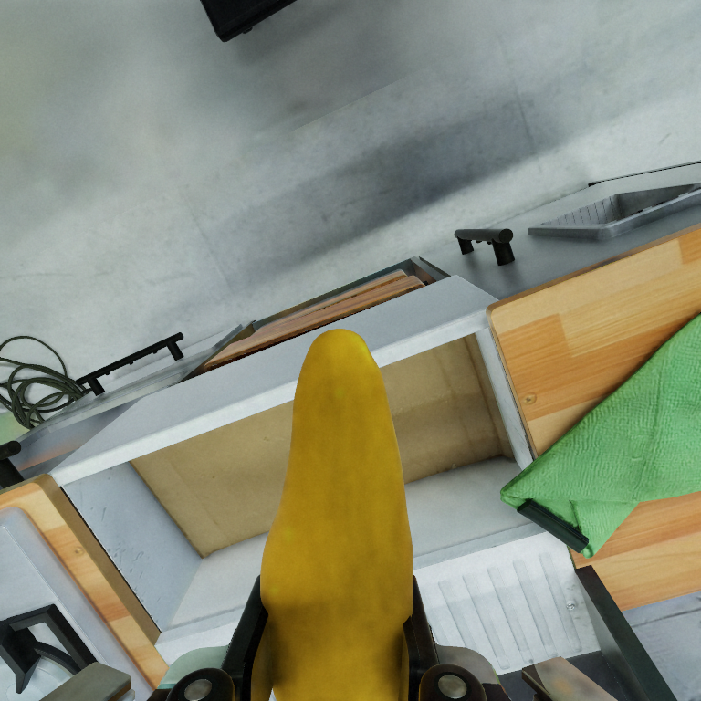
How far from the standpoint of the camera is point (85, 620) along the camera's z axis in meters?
0.316

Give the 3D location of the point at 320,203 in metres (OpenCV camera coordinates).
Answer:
(-0.055, -0.272, 0.772)

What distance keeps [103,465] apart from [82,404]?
1.545ft

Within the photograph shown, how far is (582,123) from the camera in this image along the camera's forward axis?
71.8 cm

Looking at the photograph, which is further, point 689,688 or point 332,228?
point 332,228

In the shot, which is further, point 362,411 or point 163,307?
point 163,307

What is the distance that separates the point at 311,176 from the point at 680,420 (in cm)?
68.0

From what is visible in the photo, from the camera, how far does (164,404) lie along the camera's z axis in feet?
1.213

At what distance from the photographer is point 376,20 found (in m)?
0.688

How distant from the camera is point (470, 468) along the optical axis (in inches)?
15.13

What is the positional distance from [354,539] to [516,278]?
11.37 inches

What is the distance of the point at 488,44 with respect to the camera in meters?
0.690

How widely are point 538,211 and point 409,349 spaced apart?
1.706 ft

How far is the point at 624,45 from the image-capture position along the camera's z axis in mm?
683

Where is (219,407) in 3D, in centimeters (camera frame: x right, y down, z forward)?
(-9.1, 3.9, 29.0)

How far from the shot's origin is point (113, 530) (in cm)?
33.4

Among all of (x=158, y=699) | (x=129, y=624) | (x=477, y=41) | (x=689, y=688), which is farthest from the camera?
(x=477, y=41)
